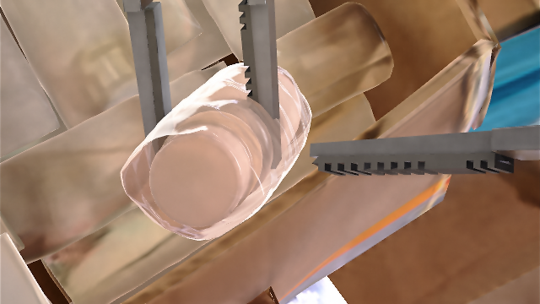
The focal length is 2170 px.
The straight-line distance between the pale pinkish cylinder @ <228, 154> and the spot at pixel <247, 279> is 237 mm.
The pale pinkish cylinder @ <228, 154> is at a depth of 644 mm.
Between the spot at pixel <341, 276> and the spot at pixel <327, 46>, the one that lies farther from the camera is the spot at pixel <341, 276>.
The direct distance between the spot at pixel <410, 169> and the spot at pixel <144, 73> works out to 156 mm.
In camera coordinates, the spot at pixel <375, 13> has a depth of 980 mm.
